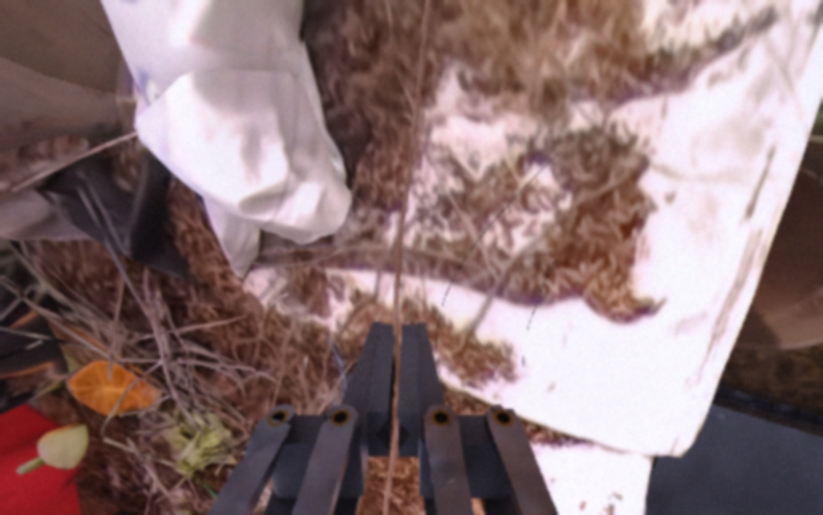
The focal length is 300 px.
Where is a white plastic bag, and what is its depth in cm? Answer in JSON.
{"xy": [196, 118], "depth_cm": 14.0}
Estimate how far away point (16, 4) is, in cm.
21.3
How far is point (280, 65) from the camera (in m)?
0.182
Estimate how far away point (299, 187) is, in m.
0.186
